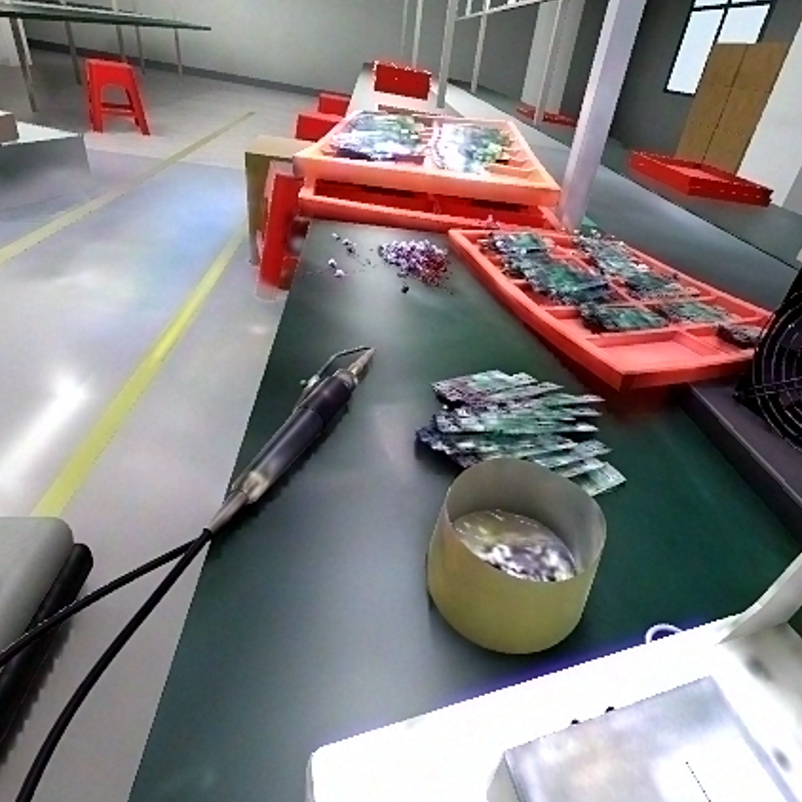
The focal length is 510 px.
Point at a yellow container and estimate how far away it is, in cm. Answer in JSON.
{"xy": [491, 609], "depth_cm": 21.5}
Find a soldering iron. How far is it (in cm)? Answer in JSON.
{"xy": [322, 405], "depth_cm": 32.1}
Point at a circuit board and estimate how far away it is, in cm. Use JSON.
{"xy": [500, 381], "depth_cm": 41.1}
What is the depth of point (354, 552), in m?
0.260
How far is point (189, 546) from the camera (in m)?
0.236
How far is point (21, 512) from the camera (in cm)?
105.1
